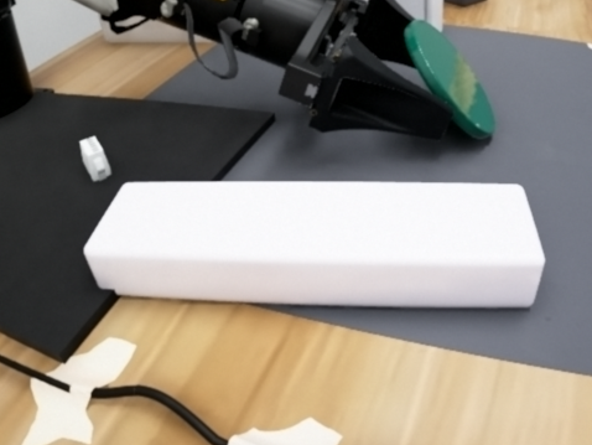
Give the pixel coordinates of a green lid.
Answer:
(436,72)

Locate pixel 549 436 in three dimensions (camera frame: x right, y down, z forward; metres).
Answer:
(0.091, 0.078, 0.176)

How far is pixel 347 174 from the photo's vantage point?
0.318m

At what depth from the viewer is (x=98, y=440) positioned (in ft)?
0.635

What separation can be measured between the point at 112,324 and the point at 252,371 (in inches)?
2.86

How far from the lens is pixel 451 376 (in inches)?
8.02

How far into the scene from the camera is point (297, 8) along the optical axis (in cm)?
31.1

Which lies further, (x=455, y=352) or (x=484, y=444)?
(x=455, y=352)

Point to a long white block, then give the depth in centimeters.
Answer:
[256, 262], 22.5 centimeters

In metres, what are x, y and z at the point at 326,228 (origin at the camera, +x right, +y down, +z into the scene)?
(0.013, 0.003, 0.233)

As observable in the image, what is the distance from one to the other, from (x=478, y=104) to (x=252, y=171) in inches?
5.83

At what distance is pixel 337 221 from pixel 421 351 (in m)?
0.065

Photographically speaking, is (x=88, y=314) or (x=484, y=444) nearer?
(x=484, y=444)

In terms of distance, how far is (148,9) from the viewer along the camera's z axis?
1.070 ft

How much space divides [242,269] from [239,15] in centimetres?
17.7

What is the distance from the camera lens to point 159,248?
0.764ft

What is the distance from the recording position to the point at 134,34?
0.547 metres

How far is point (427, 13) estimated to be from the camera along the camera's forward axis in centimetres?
42.8

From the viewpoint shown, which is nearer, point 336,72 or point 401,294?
point 401,294
